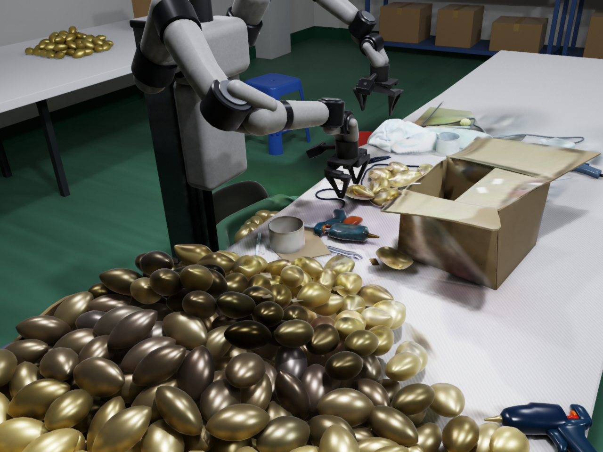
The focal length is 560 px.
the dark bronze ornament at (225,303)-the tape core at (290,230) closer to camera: dark bronze ornament
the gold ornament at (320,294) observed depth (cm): 101.5
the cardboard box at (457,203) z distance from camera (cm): 118.4
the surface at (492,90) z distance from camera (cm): 253.6
